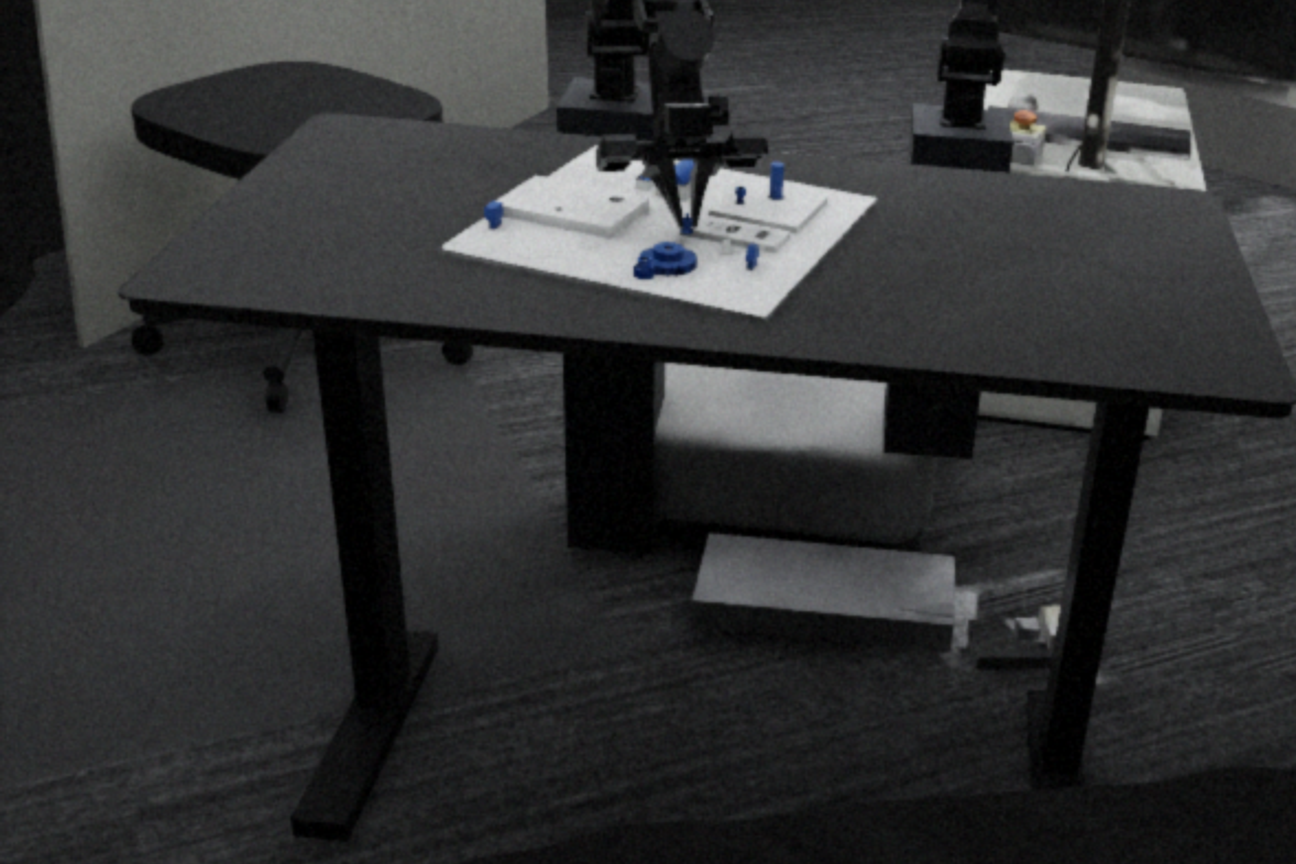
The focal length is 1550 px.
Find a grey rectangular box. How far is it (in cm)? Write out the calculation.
Location: (909, 592)
Opposite edges: (697, 580), (954, 604)
Size in pixels = sqrt((954 - 697)^2 + (604 - 580)^2) = 258 px
Real size: about 39.8 cm
Depth = focal length * real size / size in pixels = 1550 * 39.8 / 258 = 239.1 cm
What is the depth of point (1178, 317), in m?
1.687
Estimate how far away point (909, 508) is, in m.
2.470
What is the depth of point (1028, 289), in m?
1.724
